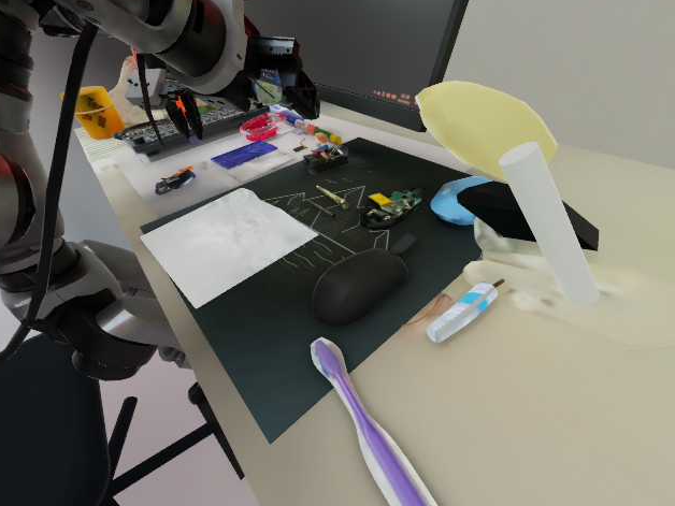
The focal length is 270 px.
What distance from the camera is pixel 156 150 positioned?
2.115ft

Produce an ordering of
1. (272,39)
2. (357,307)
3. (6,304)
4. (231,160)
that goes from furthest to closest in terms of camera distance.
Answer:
(231,160) > (6,304) > (357,307) > (272,39)

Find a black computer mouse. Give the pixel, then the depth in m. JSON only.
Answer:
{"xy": [356, 277], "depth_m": 0.276}

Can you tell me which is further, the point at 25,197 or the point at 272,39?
the point at 272,39

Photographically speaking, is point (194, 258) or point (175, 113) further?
point (175, 113)

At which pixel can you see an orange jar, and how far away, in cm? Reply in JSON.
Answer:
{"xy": [111, 120], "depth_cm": 79.1}

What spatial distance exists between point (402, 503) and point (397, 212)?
13.06 inches

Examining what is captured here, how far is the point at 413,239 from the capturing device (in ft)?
1.197

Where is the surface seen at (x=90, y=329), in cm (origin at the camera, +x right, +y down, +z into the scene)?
(-34.3, 10.8, 39.3)

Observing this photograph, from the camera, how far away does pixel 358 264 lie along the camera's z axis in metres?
0.290

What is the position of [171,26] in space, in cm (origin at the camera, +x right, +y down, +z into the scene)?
(-9.1, -12.5, 16.1)

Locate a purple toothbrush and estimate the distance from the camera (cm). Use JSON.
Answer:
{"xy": [385, 462], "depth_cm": 18.4}

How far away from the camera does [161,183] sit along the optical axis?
0.551 meters

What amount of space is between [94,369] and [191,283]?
0.686 feet

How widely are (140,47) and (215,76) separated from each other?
0.041 metres

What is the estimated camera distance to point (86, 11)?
0.143m

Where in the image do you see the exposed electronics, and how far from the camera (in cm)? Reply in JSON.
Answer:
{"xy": [372, 219], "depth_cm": 40.5}

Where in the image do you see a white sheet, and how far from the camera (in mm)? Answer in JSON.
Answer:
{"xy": [240, 234], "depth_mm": 414}

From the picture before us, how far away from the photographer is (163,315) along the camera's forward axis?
440mm

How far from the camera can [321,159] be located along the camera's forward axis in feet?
1.813

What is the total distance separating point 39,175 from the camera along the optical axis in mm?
339

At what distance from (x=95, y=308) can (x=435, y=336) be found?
1.631 ft
